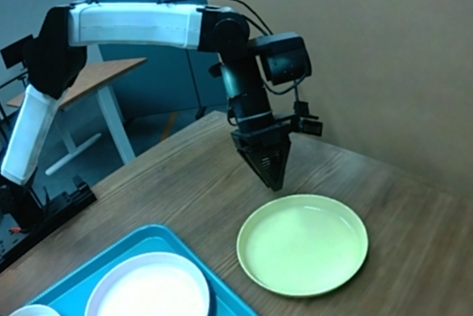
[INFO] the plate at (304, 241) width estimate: 7.3in
